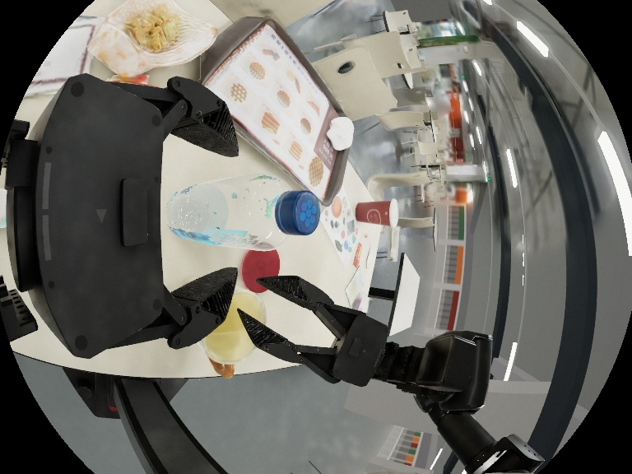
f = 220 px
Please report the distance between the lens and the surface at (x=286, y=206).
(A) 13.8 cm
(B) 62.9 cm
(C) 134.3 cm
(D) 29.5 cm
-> (A)
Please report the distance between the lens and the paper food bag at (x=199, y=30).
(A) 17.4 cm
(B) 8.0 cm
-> (A)
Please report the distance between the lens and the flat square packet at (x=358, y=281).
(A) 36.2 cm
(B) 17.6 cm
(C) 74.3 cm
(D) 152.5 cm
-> (C)
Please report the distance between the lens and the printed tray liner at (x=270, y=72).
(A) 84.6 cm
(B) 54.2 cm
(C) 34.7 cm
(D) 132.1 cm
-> (C)
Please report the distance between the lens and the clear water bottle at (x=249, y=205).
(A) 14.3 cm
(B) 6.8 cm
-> (A)
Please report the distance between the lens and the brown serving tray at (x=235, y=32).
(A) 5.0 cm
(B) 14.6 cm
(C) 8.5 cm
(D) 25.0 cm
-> (D)
